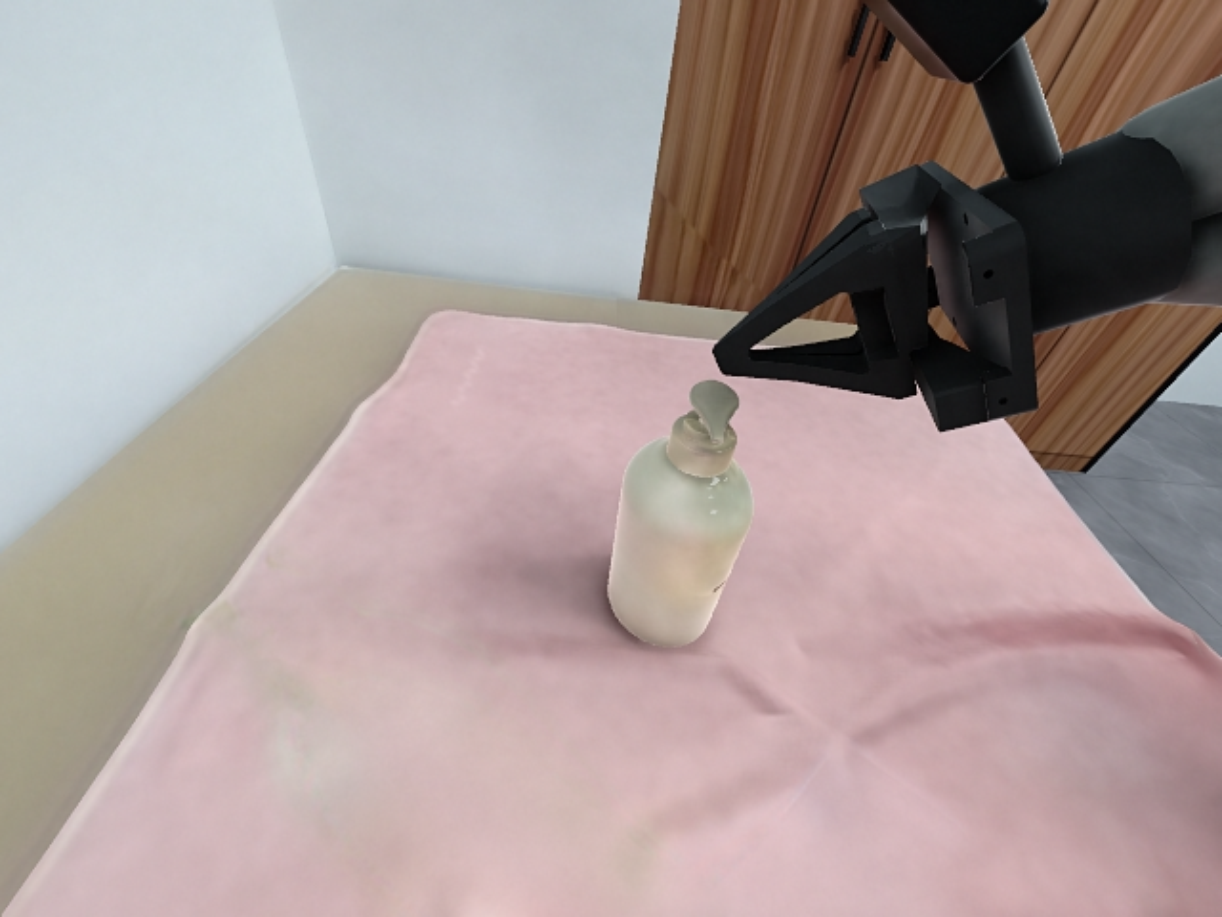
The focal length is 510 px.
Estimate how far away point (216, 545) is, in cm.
35.2
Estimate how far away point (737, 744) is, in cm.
28.6
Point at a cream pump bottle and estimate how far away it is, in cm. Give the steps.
Pixel: (659, 572)
Endpoints: (616, 524), (733, 565)
Size in the image = √((733 − 616)² + (565 − 524)²) = 124 px
True size ≈ 6.9 cm
Distance from the camera = focal length × true size / size in the image = 510 × 6.9 / 124 = 28.4 cm
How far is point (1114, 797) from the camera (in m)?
0.286
